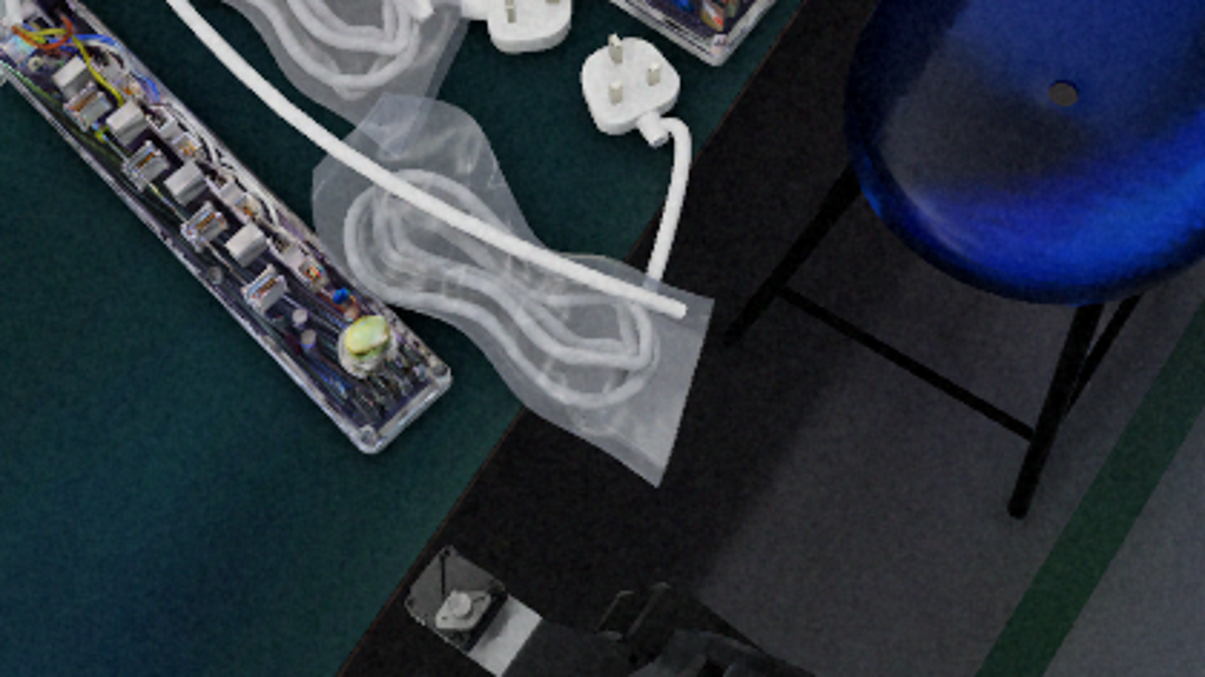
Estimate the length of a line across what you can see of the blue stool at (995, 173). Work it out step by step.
Real size ≈ 27.3 cm
Edges: (844, 83), (1172, 279)
Apparent size = sqrt((1172 - 844)^2 + (279 - 83)^2) = 382 px
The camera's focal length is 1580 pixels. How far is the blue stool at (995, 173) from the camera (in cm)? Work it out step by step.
Distance from the camera = focal length * real size / apparent size = 1580 * 27.3 / 382 = 112.9 cm
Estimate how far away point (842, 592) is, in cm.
149.0
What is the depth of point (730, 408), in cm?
155.5
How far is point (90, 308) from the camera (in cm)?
86.2
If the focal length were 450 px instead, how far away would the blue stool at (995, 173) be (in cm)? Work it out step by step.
Distance from the camera = focal length * real size / apparent size = 450 * 27.3 / 382 = 32.2 cm
